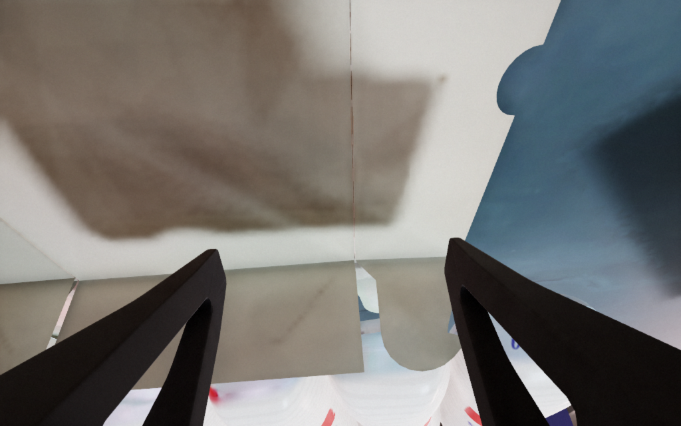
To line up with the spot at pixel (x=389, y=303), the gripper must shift right.
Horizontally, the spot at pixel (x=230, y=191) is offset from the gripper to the left.
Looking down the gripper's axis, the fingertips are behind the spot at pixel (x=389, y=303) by 0.027 m.
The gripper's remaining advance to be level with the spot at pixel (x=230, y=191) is 0.033 m.
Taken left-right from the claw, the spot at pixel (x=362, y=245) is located 0.014 m to the right.
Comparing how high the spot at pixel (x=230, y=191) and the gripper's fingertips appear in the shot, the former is higher.
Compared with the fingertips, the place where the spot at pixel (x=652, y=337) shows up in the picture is lower.
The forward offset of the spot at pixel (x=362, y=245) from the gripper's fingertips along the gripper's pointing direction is 0.046 m.
